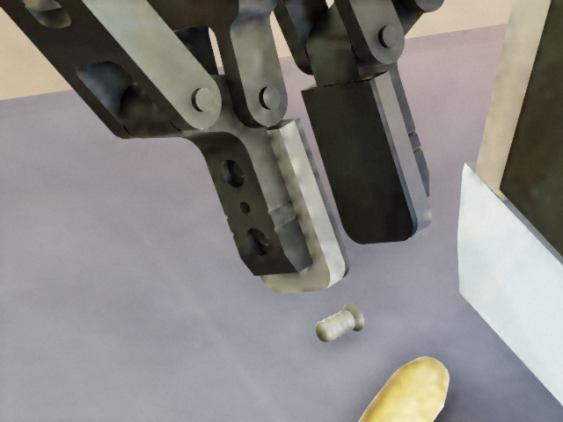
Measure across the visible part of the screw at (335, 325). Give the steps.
Real size ≈ 1.1 cm
Edges: (316, 335), (361, 313)
Apparent size = √((361 - 316)² + (335 - 313)²) = 50 px
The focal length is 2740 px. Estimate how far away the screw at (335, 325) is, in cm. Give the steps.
Distance from the camera = focal length · real size / apparent size = 2740 · 1.1 / 50 = 60.3 cm
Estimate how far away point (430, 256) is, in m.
0.65
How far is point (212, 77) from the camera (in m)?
0.58
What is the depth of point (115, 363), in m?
0.60
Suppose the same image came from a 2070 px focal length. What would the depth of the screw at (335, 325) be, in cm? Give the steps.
Distance from the camera = focal length · real size / apparent size = 2070 · 1.1 / 50 = 45.5 cm
